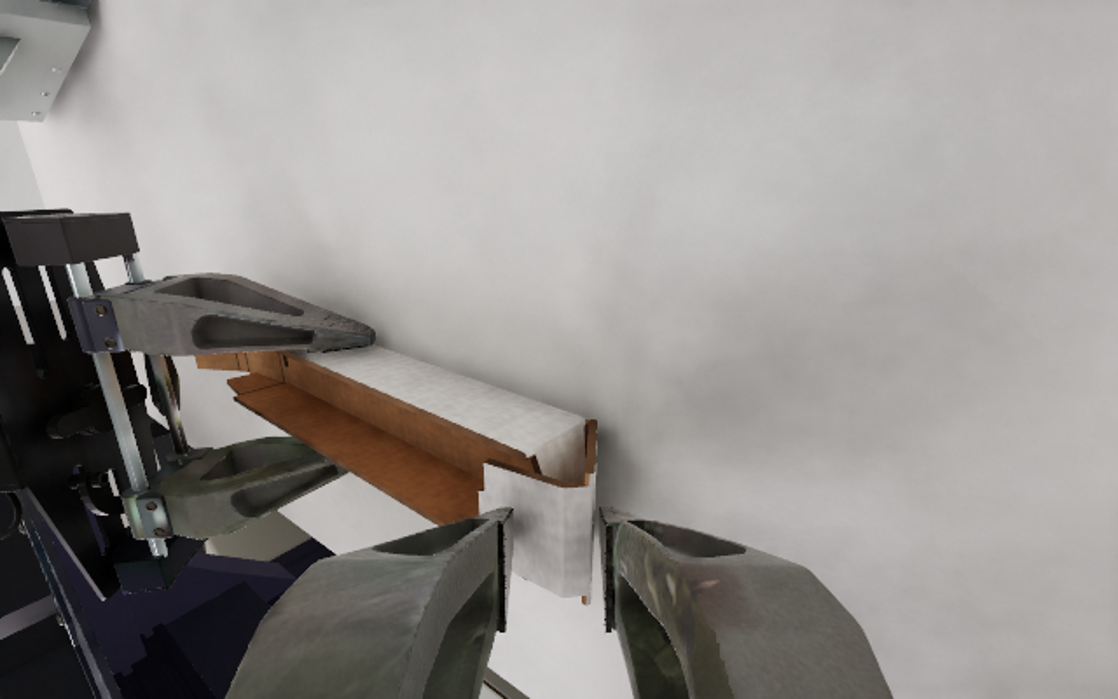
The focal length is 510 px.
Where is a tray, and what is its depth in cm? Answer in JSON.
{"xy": [379, 406], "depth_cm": 21.9}
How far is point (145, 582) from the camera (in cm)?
20.7
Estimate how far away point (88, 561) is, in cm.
19.7
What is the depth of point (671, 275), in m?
0.124
